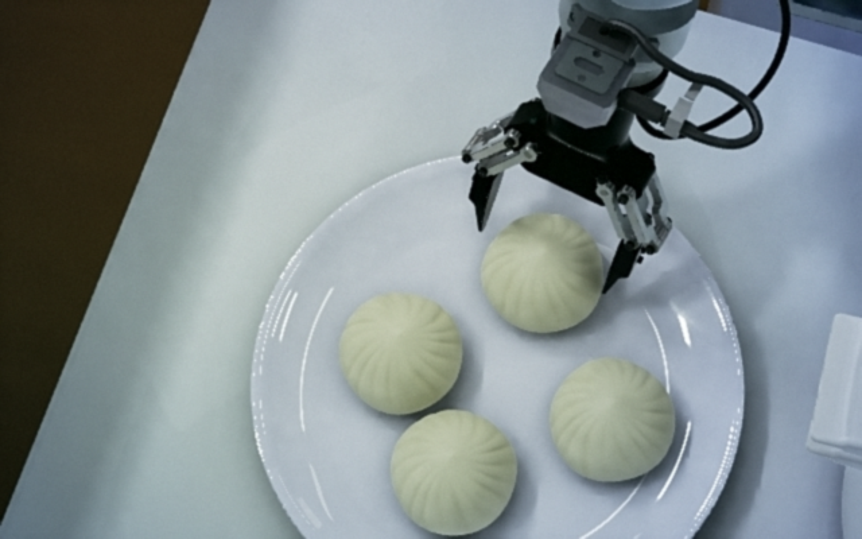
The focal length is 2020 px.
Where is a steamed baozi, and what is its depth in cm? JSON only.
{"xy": [523, 266], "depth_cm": 127.7}
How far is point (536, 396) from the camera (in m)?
1.298
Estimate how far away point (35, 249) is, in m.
2.139
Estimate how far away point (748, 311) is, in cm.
132.1
